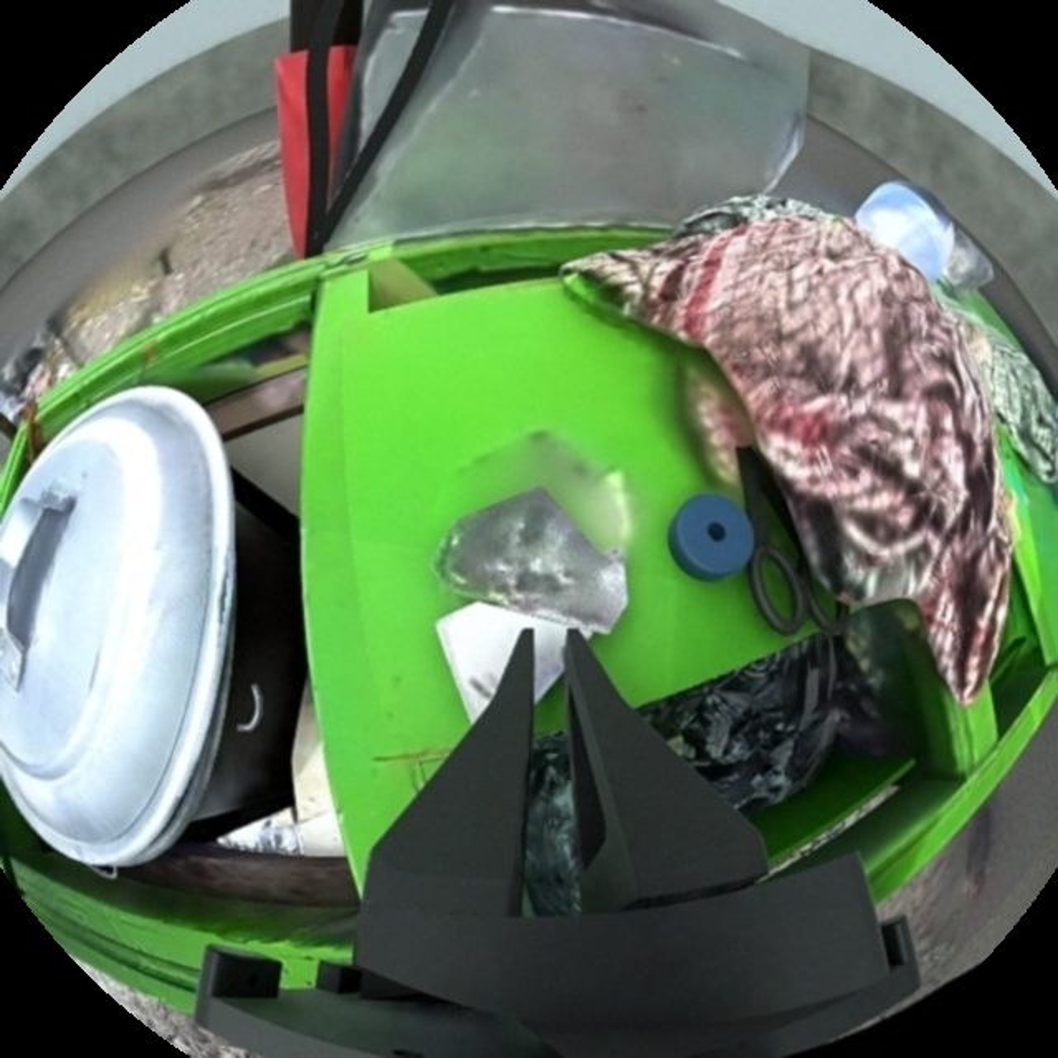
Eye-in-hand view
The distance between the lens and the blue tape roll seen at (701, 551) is 14.0 centimetres.
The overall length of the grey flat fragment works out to 6.2 centimetres.
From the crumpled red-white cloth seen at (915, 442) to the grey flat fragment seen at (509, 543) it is 15.3 centimetres.
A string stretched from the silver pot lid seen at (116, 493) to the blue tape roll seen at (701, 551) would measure 24.3 centimetres.
